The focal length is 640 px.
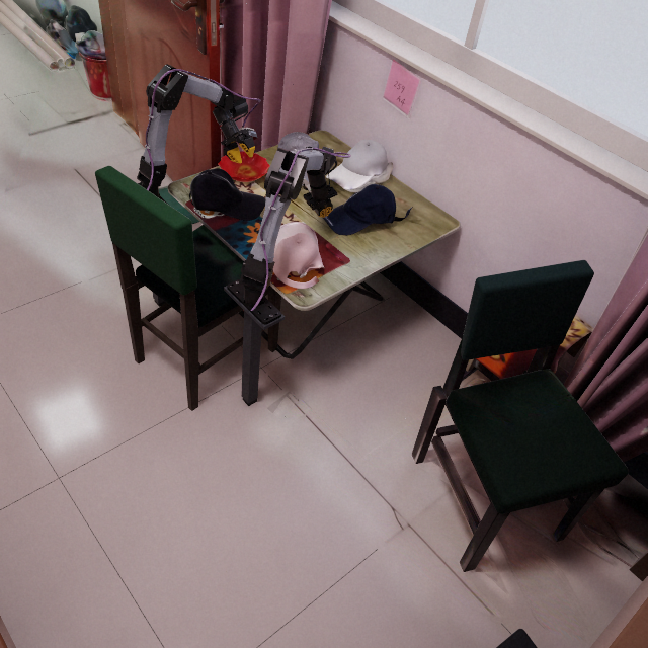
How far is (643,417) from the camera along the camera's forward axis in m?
2.058

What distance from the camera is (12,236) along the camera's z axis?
2.805m

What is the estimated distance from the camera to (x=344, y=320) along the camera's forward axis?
267.4 centimetres

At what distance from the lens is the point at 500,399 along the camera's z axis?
1893 millimetres

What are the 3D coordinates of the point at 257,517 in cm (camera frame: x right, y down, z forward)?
(-21.0, 61.5, 202.2)

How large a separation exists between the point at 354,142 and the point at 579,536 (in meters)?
1.727

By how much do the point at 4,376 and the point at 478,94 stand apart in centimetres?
191.9

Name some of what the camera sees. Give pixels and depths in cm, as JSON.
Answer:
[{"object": "pink paper note", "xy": [402, 89], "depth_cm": 235.3}, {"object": "light grey cap", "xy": [365, 151], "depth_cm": 245.9}, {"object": "pink cap", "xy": [300, 250], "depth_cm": 202.4}, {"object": "navy cap", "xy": [372, 199], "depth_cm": 227.2}, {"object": "black baseball cap", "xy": [205, 193], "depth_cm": 222.0}]

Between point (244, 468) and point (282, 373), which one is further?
point (282, 373)

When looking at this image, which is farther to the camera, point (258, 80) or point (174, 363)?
point (258, 80)

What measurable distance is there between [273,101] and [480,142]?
893 millimetres

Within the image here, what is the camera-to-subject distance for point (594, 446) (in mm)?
1802

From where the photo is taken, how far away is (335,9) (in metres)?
2.497

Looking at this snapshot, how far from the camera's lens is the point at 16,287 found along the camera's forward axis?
259.7 cm

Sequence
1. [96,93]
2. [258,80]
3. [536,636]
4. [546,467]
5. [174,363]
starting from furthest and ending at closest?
1. [96,93]
2. [258,80]
3. [174,363]
4. [536,636]
5. [546,467]

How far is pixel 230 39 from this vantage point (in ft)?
8.281

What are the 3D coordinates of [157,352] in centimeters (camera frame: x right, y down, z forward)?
(-63.8, 11.0, 244.1)

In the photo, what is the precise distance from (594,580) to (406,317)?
121.2cm
